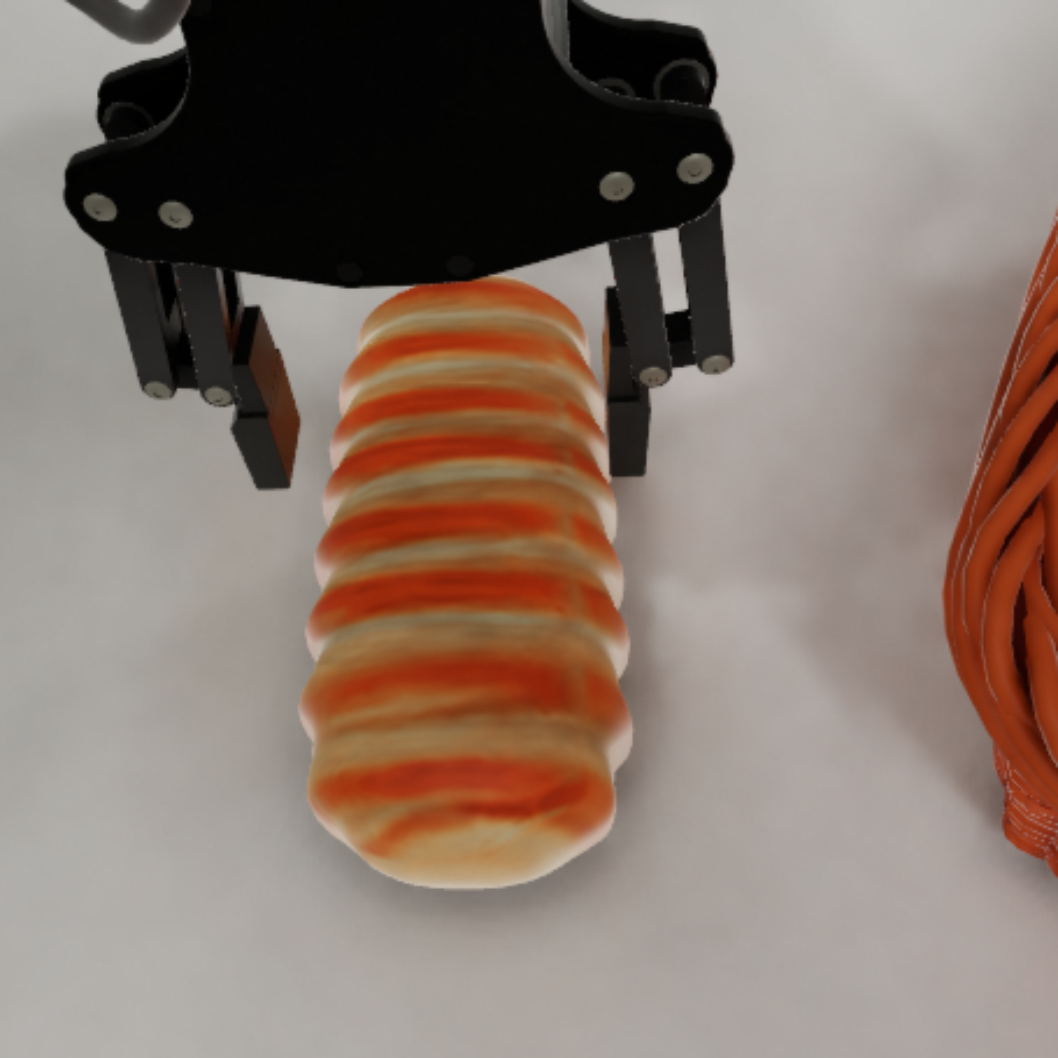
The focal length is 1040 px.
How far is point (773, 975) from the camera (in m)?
0.189
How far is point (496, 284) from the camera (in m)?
0.242
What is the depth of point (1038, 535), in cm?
12.6
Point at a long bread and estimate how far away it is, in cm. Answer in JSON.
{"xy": [417, 717], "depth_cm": 18.2}
